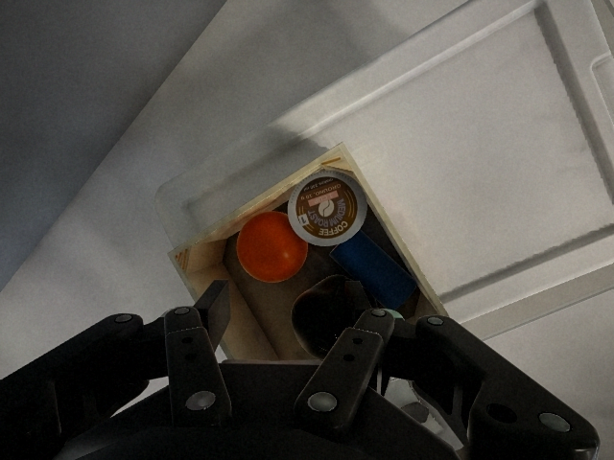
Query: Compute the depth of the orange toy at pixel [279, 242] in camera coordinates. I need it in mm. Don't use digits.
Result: two hundred thirteen millimetres
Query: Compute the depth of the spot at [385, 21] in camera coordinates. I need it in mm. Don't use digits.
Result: three hundred forty-one millimetres
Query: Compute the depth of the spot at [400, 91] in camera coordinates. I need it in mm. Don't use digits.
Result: two hundred thirty-seven millimetres
